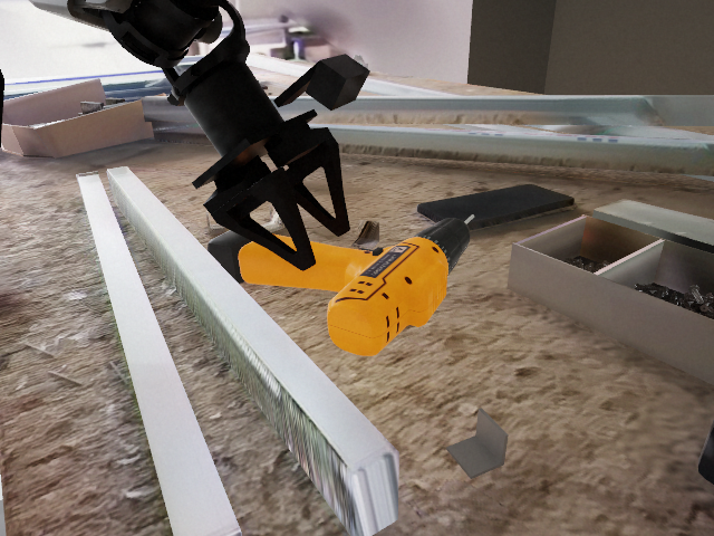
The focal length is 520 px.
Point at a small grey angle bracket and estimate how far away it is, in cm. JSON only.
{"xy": [478, 460], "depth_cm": 27.2}
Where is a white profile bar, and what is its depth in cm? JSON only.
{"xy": [338, 465], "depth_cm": 22.5}
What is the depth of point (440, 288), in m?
0.39
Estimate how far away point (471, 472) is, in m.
0.27
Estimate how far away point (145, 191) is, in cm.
55.3
